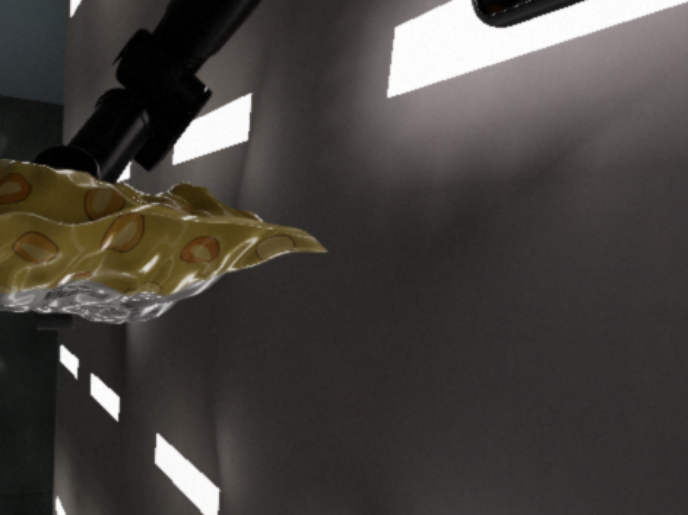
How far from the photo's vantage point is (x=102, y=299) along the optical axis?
0.928ft

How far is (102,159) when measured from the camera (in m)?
0.674

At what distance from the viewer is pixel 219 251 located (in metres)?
0.263

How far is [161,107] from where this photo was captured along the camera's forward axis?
80.8 centimetres

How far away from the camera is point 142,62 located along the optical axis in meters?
0.780

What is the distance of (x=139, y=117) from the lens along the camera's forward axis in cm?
76.6

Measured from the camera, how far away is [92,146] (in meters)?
0.673

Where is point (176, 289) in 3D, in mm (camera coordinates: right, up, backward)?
(-86, -16, -279)

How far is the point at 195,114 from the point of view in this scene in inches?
32.17
